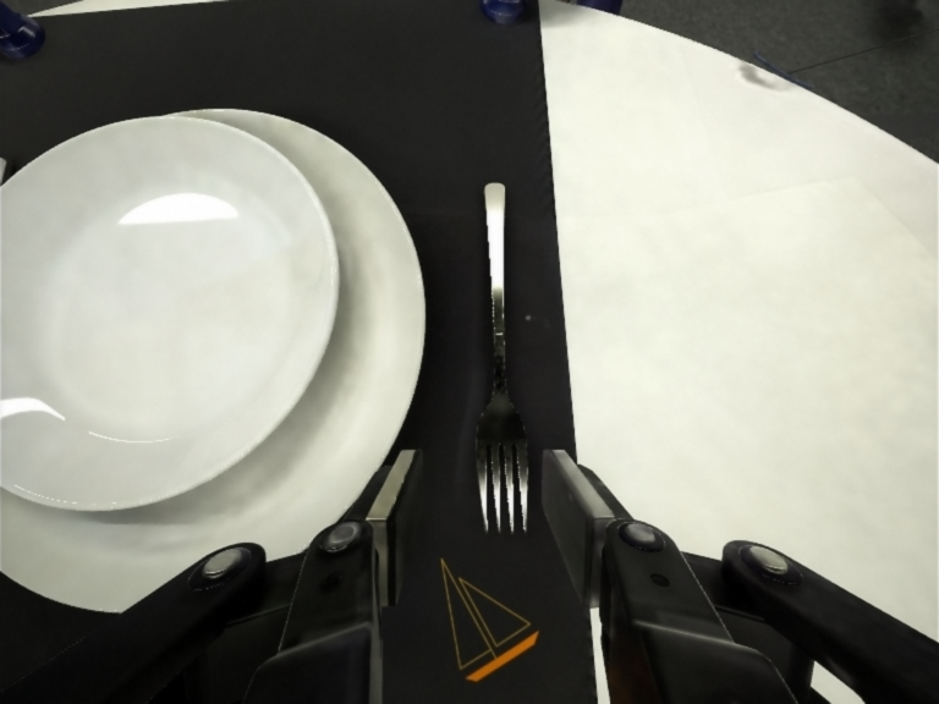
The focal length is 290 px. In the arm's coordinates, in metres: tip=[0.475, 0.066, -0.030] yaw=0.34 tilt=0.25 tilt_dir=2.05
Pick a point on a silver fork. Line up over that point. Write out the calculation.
Silver fork: pixel (504, 416)
Spot straight below the gripper: (481, 449)
Offset right in the picture ≈ 0.012 m
Offset up in the picture ≈ 0.016 m
Picture right, in the arm's axes = (cos(yaw), sin(yaw)) = (cos(0.34), sin(0.34)) = (0.943, 0.333)
Picture up, in the arm's axes = (-sin(yaw), cos(yaw)) = (-0.333, 0.943)
Move = offset right * picture right + offset up * picture up = 0.012 * (0.943, 0.333) + 0.016 * (-0.333, 0.943) = (0.006, 0.019) m
Goal = tip + move = (0.475, 0.066) + (0.006, 0.019) = (0.481, 0.085) m
Distance to move = sqrt(0.006^2 + 0.019^2) = 0.01992 m
Lined up before the move (within 0.02 m)? 0.01992 < 0.02, so yes
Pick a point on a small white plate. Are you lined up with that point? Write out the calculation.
Small white plate: pixel (201, 308)
Spot straight below the gripper: (481, 449)
Offset right in the picture ≈ -0.143 m
Offset up in the picture ≈ 0.071 m
Picture right, in the arm's axes = (cos(yaw), sin(yaw)) = (cos(0.34), sin(0.34)) = (0.943, 0.333)
Picture up, in the arm's axes = (-sin(yaw), cos(yaw)) = (-0.333, 0.943)
Move = offset right * picture right + offset up * picture up = -0.143 * (0.943, 0.333) + 0.071 * (-0.333, 0.943) = (-0.158, 0.019) m
Goal = tip + move = (0.475, 0.066) + (-0.158, 0.019) = (0.317, 0.085) m
Distance to move = sqrt((-0.158)^2 + 0.019^2) = 0.159 m
Lined up (within 0.02 m)? 0.159 >= 0.02, so no
